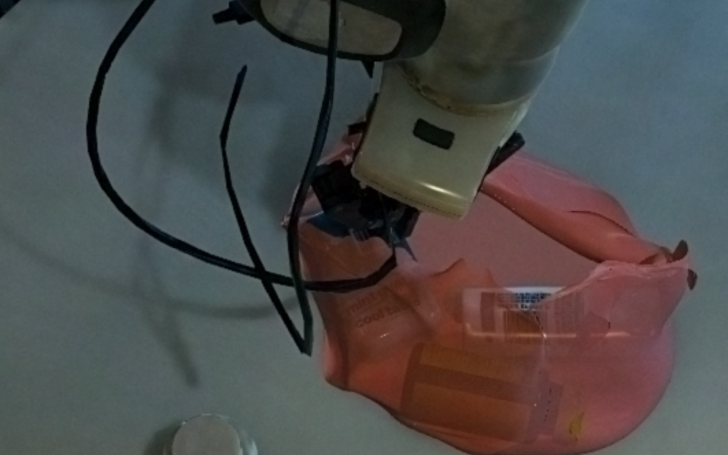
[request] How far is point column 477, row 110 from me, looking through this camera? In feet, please. Roughly is fine. Write numbers in words.
[reply] Four feet.
[request] From where this photo was taken, how far away is point column 129, row 244? In feet, please. Roughly is fine. Write numbers in words.
[reply] Five feet.
[request] Find the real distance, not the image one, between point column 436, row 65 and point column 642, row 161. In feet, please. Roughly is fine. Write numbers in words.
[reply] One foot.
[request] Relative to the camera, is point column 436, row 65 farther off than point column 172, row 221? Answer yes or no.
[reply] No.
[request] Work out how far point column 642, row 161 is from the camera's viewpoint. In feet, please. Roughly is fine. Write numbers in words.
[reply] Five feet.
[request] how far away is point column 353, row 418 from the camera in this shot
In feet, please. Roughly is fine. Write numbers in words.
[reply] Four feet.
[request] How far is point column 80, row 218 from me, looking through this camera? In feet, please. Roughly is fine. Write numbers in words.
[reply] Five feet.
[request] Not the pixel distance, the real one: how far is point column 172, row 221 from point column 477, row 110? In feet, please. Roughly is fine. Write numbers in words.
[reply] One foot.
